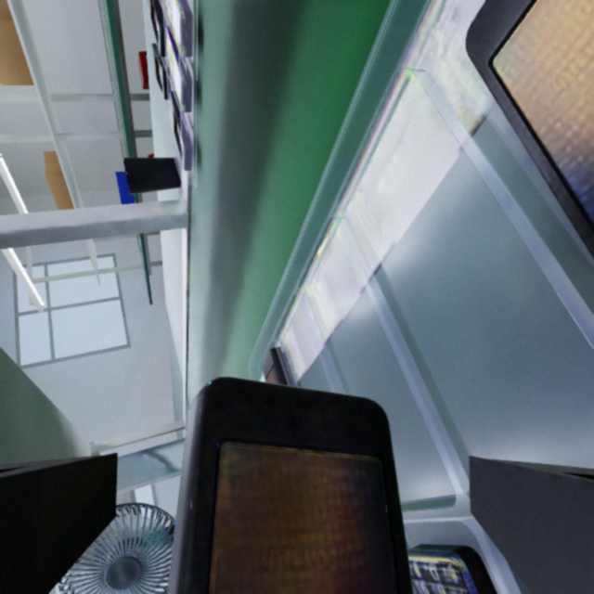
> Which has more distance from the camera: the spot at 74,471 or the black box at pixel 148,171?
The black box at pixel 148,171, it's more distant.
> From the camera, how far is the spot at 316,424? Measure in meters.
Somewhere near 0.107 meters.
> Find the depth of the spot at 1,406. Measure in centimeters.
Roughly 109.5 centimeters.
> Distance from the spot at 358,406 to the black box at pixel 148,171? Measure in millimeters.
approx 815 millimeters
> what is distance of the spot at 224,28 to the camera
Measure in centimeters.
The camera is 43.5 centimeters from the spot at 224,28.
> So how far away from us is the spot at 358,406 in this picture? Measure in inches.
4.5 inches, roughly.
